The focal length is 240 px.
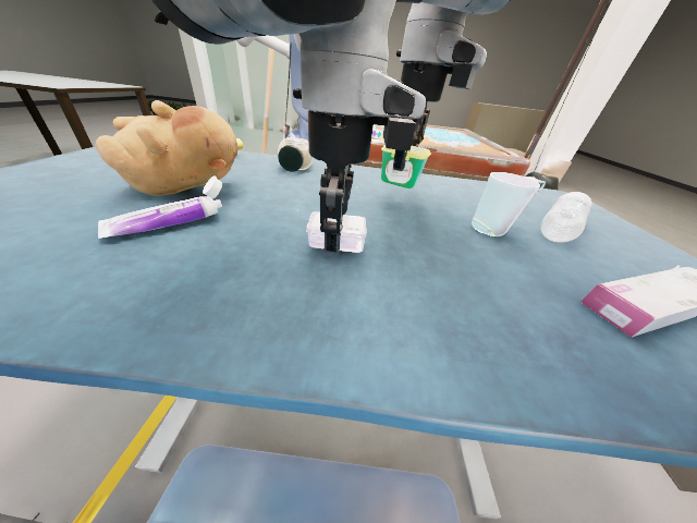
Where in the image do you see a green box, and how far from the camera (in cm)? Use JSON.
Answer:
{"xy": [415, 166], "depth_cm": 45.5}

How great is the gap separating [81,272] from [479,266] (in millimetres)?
526

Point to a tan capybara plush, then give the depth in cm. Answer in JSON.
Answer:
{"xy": [167, 142], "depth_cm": 40.6}

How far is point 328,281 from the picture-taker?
31.0 centimetres

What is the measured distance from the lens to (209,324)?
0.24m

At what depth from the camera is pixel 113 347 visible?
0.701ft

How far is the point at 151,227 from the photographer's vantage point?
349 millimetres

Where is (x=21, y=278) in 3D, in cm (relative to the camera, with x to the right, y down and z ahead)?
(-36.3, 1.9, 26.5)

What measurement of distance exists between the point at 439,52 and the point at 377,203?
0.26 metres

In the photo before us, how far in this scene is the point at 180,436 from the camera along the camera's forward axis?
2.553 feet

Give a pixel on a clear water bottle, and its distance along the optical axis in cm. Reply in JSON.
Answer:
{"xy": [576, 207], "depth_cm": 44.6}

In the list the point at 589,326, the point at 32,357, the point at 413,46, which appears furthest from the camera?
the point at 413,46

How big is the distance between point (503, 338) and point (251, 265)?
0.32m

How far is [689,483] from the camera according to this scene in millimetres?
812

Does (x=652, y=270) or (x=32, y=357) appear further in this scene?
(x=652, y=270)

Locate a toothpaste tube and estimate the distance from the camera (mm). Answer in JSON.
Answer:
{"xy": [145, 220], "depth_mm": 344}

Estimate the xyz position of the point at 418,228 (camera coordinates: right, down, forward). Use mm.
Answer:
(133, -63, 454)

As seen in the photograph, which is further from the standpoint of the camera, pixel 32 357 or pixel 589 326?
pixel 589 326

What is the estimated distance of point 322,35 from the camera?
202 millimetres

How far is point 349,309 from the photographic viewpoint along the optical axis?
275 mm

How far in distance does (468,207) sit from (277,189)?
0.45 meters

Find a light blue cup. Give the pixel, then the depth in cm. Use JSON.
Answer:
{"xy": [500, 210], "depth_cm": 42.2}
